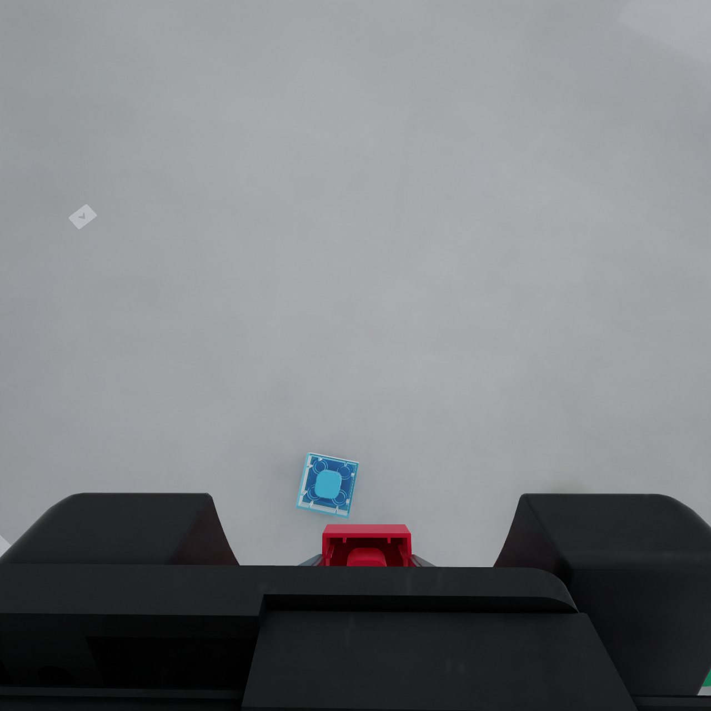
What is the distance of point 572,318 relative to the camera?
0.932 feet

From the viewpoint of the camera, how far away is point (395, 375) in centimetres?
27.5

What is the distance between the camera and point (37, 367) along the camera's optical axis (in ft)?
0.906

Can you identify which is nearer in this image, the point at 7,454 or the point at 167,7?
the point at 7,454

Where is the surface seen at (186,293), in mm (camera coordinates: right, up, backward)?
(-122, 45, -288)

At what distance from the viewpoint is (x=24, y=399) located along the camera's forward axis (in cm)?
27.1

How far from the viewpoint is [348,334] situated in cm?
28.1

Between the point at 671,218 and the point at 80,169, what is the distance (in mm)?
453

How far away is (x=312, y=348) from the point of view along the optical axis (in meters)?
0.279

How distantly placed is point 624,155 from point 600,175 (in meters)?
0.027

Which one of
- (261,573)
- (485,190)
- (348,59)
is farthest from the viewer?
(348,59)

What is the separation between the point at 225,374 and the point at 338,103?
0.234 meters

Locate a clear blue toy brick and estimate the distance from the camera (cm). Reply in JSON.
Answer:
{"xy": [339, 475], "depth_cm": 24.3}

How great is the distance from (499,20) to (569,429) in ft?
1.130

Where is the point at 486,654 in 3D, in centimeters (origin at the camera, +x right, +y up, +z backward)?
(1.1, -2.4, -3.3)

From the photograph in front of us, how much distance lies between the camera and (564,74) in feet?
1.082

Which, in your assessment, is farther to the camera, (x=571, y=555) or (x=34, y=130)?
(x=34, y=130)

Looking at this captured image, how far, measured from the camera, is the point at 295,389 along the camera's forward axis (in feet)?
0.895
